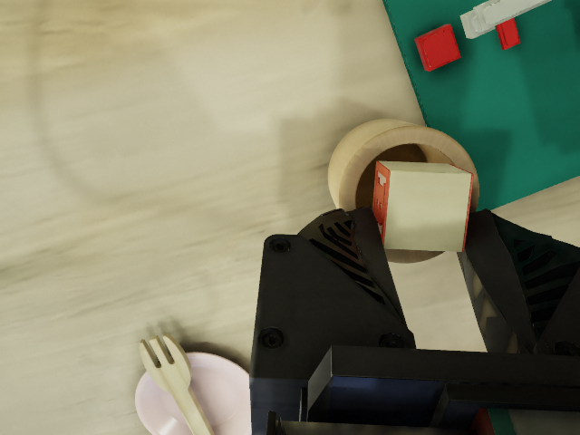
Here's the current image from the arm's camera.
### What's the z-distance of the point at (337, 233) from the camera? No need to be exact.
About 18 cm.

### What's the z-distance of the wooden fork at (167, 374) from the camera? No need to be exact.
About 29 cm.

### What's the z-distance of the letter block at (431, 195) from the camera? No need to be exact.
About 18 cm.

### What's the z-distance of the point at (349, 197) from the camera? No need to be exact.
About 20 cm.

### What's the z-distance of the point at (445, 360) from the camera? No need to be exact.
About 10 cm.

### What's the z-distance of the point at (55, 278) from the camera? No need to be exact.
About 29 cm.

